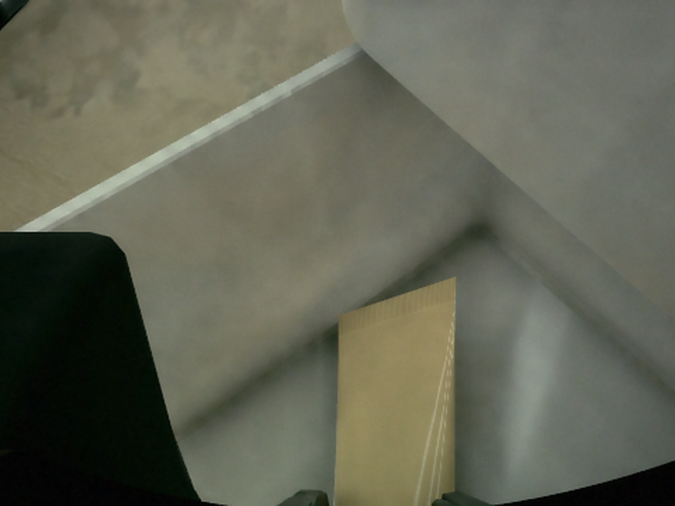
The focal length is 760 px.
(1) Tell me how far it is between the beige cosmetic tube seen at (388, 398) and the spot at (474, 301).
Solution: about 4.6 centimeters
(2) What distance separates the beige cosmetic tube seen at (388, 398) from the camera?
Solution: about 13.6 centimeters
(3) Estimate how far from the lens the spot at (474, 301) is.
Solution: about 17.4 centimeters
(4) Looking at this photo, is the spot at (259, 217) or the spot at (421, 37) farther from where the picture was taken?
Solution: the spot at (259, 217)
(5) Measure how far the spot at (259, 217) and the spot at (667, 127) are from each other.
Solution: about 7.4 centimeters
